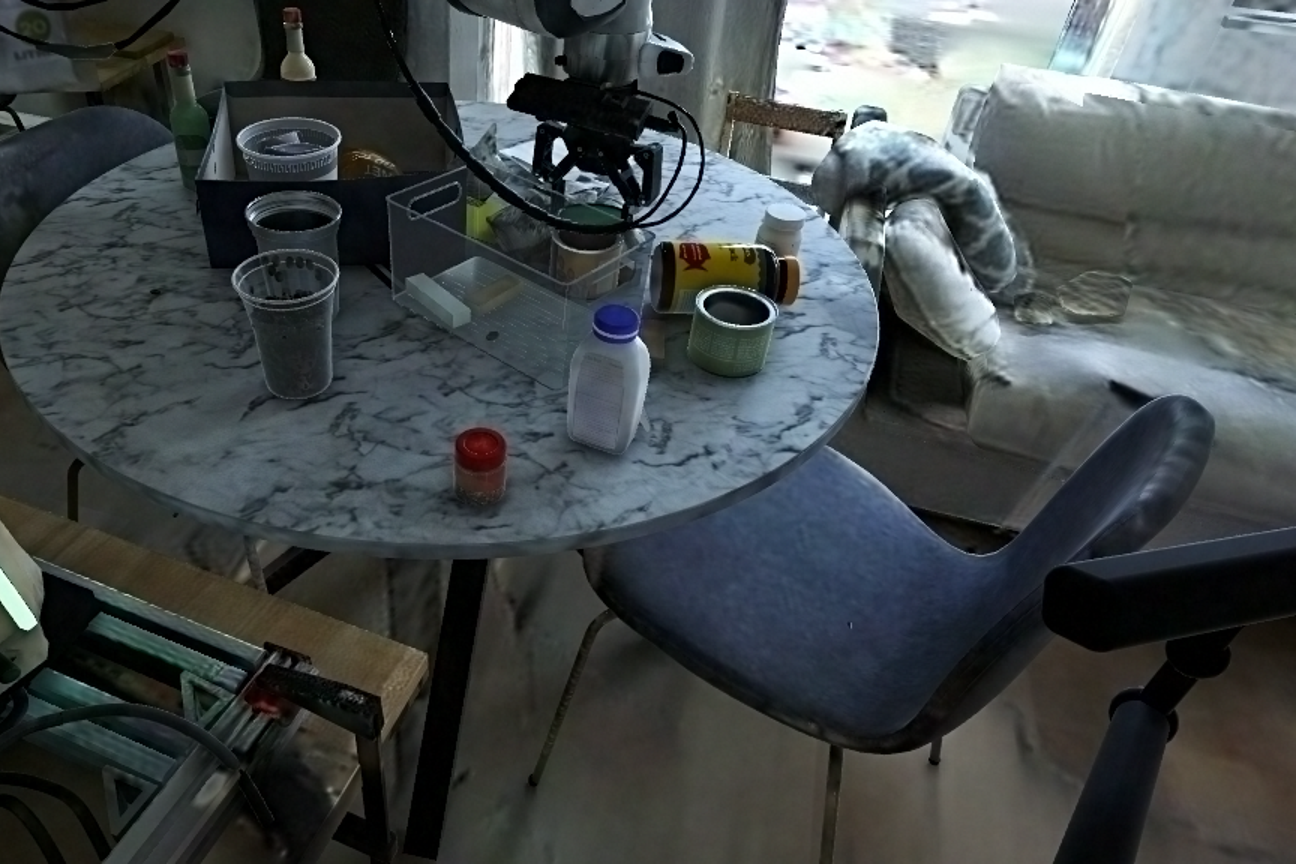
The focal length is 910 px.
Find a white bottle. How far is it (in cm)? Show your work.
Position in the image: (600, 374)
Edge pixels: (568, 387), (644, 398)
Size in the image = sqrt((644 - 568)^2 + (398 - 387)^2) = 77 px
True size: about 6.9 cm
Distance = focal length * true size / size in the image = 910 * 6.9 / 77 = 81.5 cm
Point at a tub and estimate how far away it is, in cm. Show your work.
Position in the image: (738, 320)
Edge pixels: (693, 322), (769, 341)
Size in the image = sqrt((769 - 693)^2 + (341 - 322)^2) = 78 px
True size: about 8.0 cm
Distance = focal length * true size / size in the image = 910 * 8.0 / 78 = 93.3 cm
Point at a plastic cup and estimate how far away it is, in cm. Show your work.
Position in the image: (311, 372)
Edge pixels: (285, 249), (285, 398)
Size in the image = 398 - 249 = 149 px
True size: about 14.4 cm
Distance = focal length * true size / size in the image = 910 * 14.4 / 149 = 87.9 cm
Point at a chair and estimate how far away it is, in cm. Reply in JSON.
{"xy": [804, 599], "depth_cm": 115.7}
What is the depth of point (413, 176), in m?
1.03
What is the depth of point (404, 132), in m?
1.27
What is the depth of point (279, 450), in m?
0.83
